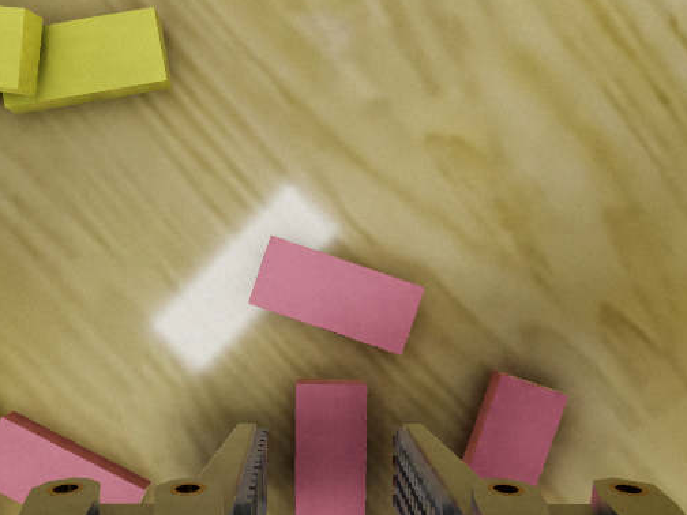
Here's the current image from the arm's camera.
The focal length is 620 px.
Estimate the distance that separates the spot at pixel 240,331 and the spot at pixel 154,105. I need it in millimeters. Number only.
69

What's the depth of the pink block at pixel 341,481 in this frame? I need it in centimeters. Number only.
17.1

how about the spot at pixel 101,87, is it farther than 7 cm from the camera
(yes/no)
Yes.

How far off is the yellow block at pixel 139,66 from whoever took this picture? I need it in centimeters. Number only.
16.9

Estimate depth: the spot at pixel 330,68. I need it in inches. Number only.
7.1

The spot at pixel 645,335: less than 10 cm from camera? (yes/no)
No.

